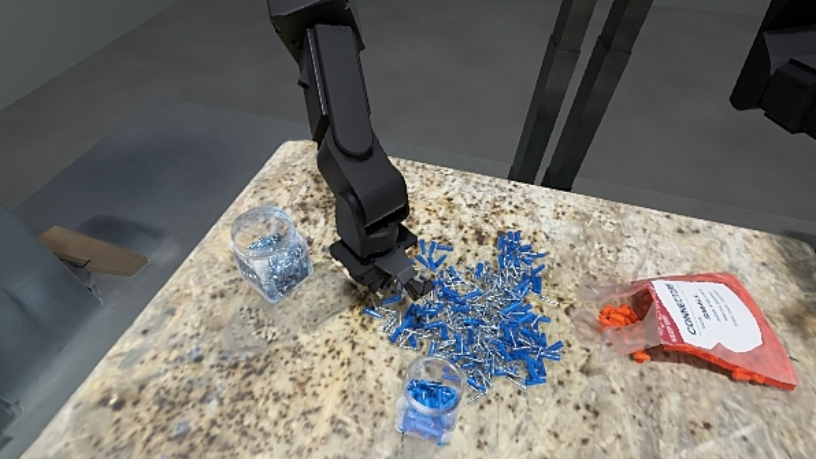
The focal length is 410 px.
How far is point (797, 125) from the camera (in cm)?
60.4
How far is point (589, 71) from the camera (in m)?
0.859
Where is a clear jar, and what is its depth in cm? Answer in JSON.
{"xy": [425, 428], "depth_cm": 45.7}
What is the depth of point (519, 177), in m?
1.029
